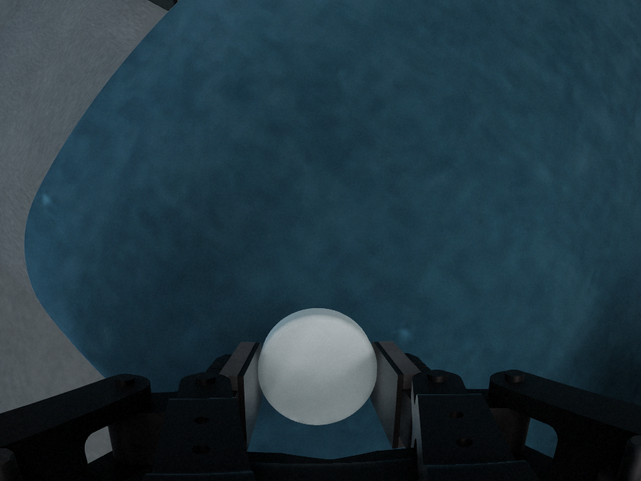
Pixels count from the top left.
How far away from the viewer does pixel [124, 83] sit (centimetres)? Approx. 20.0 centimetres.
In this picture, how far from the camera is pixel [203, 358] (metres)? Approx. 0.203 metres.
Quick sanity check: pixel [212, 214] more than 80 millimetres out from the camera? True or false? True.
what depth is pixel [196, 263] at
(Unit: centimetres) Approx. 20.3 centimetres.
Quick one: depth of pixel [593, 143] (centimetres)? Approx. 21.6 centimetres.
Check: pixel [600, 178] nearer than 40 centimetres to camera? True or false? True.
